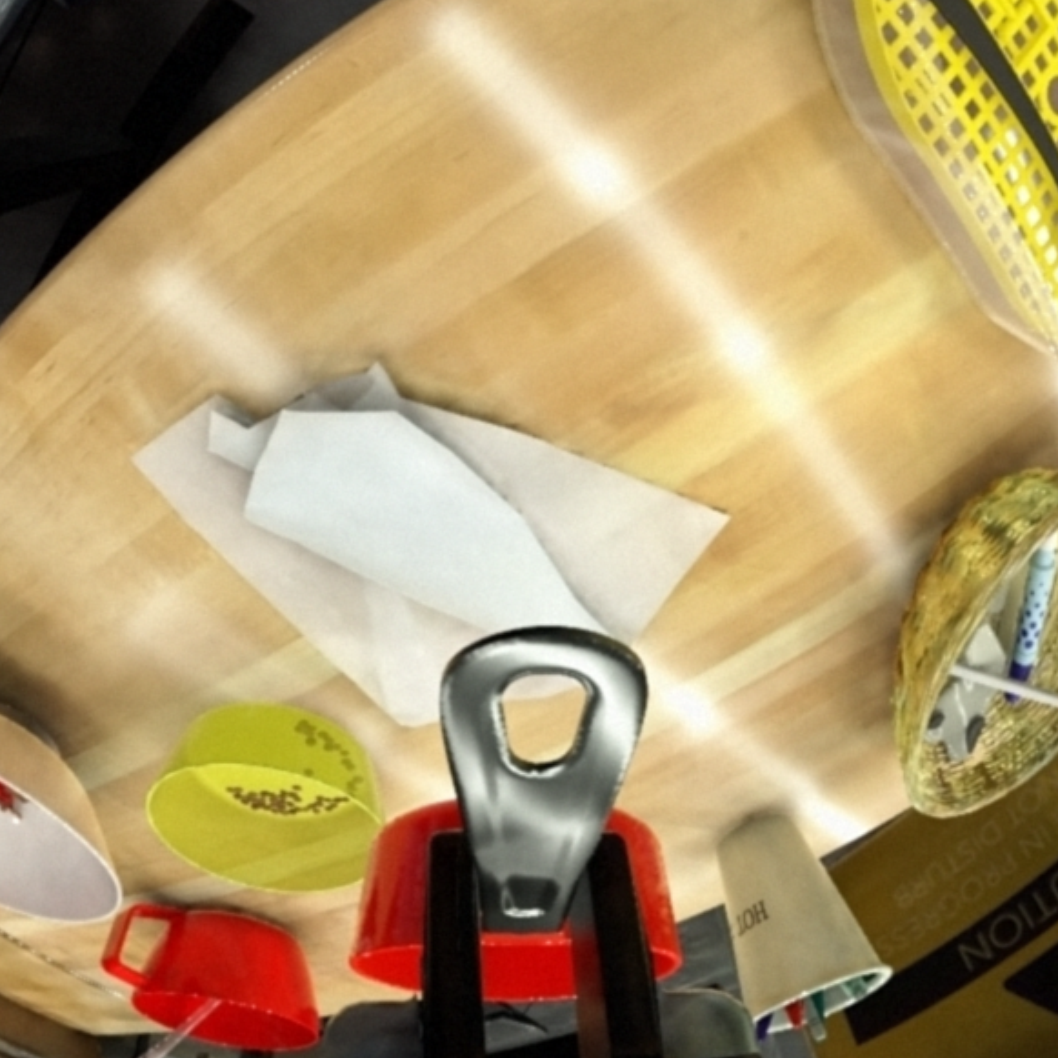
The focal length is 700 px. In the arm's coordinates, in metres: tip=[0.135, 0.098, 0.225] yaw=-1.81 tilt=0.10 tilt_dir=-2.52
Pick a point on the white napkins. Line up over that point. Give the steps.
White napkins: pixel (409, 517)
Where the gripper would land: (467, 406)
Gap right in the picture ≈ -0.022 m
Gap up in the picture ≈ -0.037 m
Picture right, in the arm's axes = (cos(yaw), sin(yaw)) = (cos(-1.81), sin(-1.81)) = (-0.237, -0.972)
Picture up, in the arm's axes = (-sin(yaw), cos(yaw)) = (0.972, -0.237)
Move = gap right × picture right + gap up × picture up = -0.022 × (-0.237, -0.972) + (-0.037) × (0.972, -0.237) = (-0.031, 0.030) m
New position = tip + move = (0.135, 0.098) + (-0.031, 0.030) = (0.104, 0.128) m
Distance to move = √((-0.031)² + 0.030²) = 0.043 m
Lined up to begin with (within 0.02 m)? 0.043 ≥ 0.02, so no
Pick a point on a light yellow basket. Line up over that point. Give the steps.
Light yellow basket: pixel (968, 564)
Where the gripper would land: (467, 406)
Gap right in the picture ≈ 0.213 m
Gap up in the picture ≈ -0.061 m
Picture right, in the arm's axes = (cos(yaw), sin(yaw)) = (cos(-1.81), sin(-1.81)) = (-0.237, -0.972)
Picture up, in the arm's axes = (-sin(yaw), cos(yaw)) = (0.972, -0.237)
Move = gap right × picture right + gap up × picture up = 0.213 × (-0.237, -0.972) + (-0.061) × (0.972, -0.237) = (-0.110, -0.193) m
New position = tip + move = (0.135, 0.098) + (-0.110, -0.193) = (0.025, -0.095) m
Distance to move = √((-0.110)² + (-0.193)²) = 0.222 m
Lined up to begin with (within 0.02 m)? 0.222 ≥ 0.02, so no
